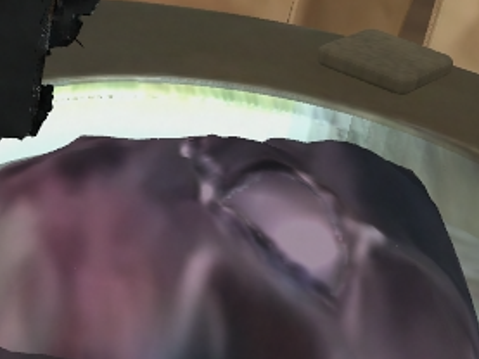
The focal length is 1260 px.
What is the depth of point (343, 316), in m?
0.278
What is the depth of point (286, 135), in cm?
38.3
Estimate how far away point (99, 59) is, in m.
0.378
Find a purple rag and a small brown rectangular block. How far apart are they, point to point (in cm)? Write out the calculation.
Purple rag: at (275, 251), depth ≈ 29.3 cm
Small brown rectangular block: at (364, 59), depth ≈ 40.2 cm
Gap in the image plane ≈ 6.1 cm
Depth gap = 40.2 - 29.3 = 10.9 cm
Distance = sqrt(gap in the image plane^2 + depth gap^2) = sqrt(6.1^2 + 10.9^2) = 12.5 cm
